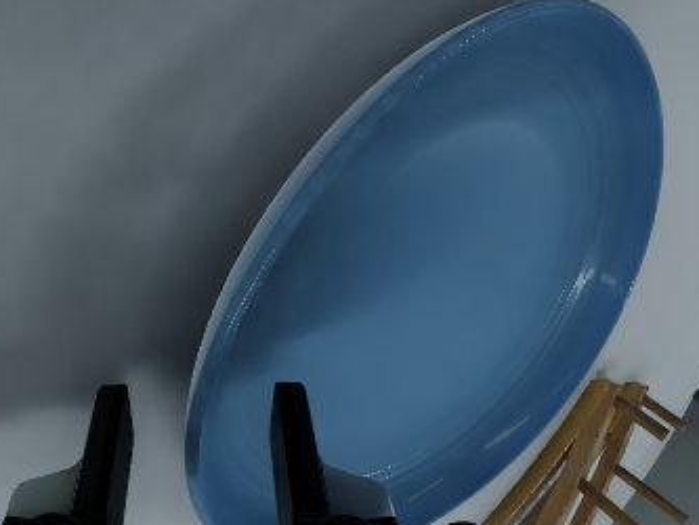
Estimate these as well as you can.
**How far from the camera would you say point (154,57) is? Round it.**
10 cm

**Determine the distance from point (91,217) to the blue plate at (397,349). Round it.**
11 cm

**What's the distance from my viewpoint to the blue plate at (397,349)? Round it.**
18 cm

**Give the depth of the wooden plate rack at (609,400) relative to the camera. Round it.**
33 cm

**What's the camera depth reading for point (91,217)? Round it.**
10 cm

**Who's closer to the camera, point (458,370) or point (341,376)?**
Point (341,376)

